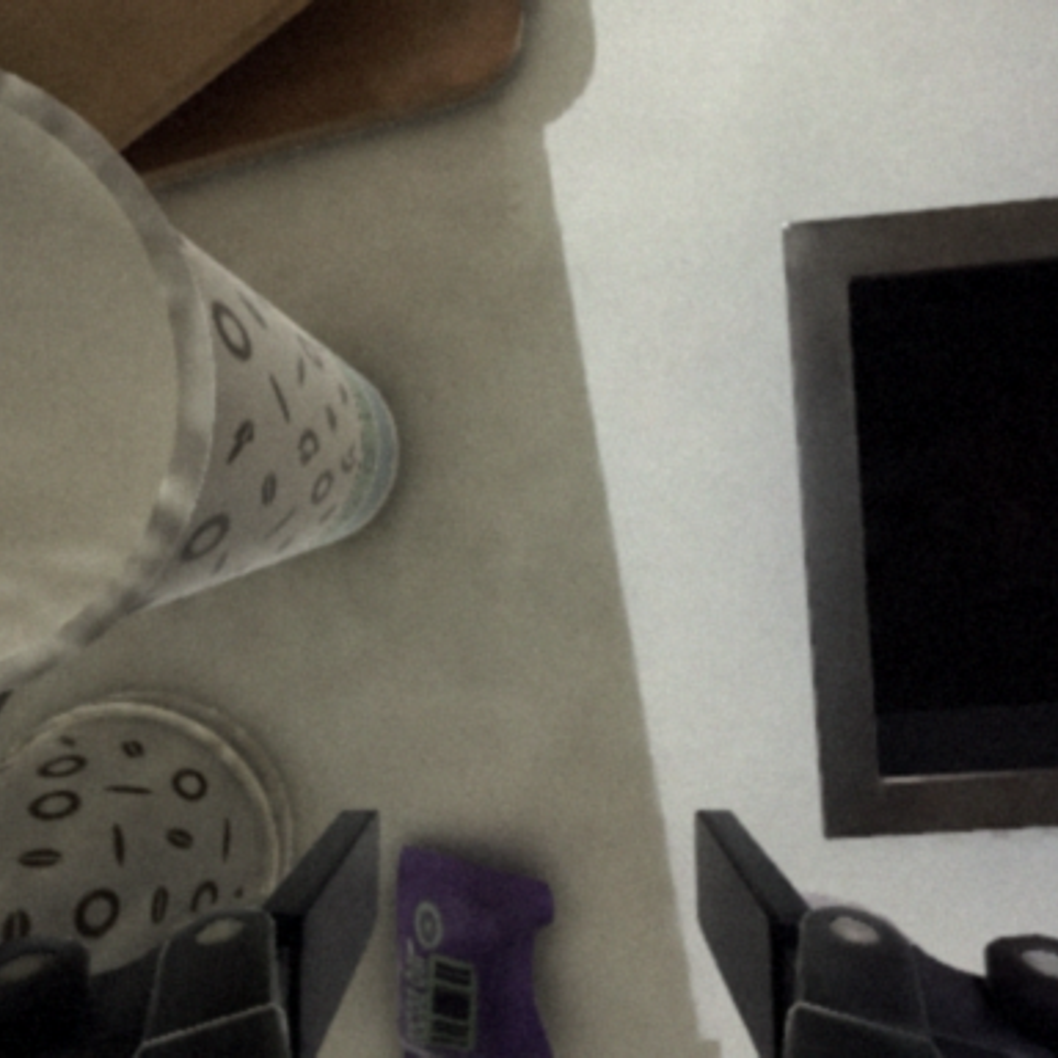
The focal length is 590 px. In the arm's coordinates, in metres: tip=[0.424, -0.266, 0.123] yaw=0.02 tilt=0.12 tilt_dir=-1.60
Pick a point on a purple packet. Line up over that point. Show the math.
Purple packet: at (469, 965)
Going straight down, the gripper lands at: (538, 727)
Offset right in the picture ≈ -0.020 m
Offset up in the picture ≈ -0.061 m
Picture right, in the arm's axes = (cos(yaw), sin(yaw)) = (cos(0.02), sin(0.02)) = (1.000, 0.020)
Picture up, in the arm's axes = (-sin(yaw), cos(yaw)) = (-0.020, 1.000)
Move = offset right × picture right + offset up × picture up = -0.020 × (1.000, 0.020) + (-0.061) × (-0.020, 1.000) = (-0.019, -0.061) m
Target = tip + move = (0.424, -0.266) + (-0.019, -0.061) = (0.405, -0.327) m
Distance to move = √((-0.019)² + (-0.061)²) = 0.064 m
Lined up to begin with (within 0.02 m)? 0.064 ≥ 0.02, so no
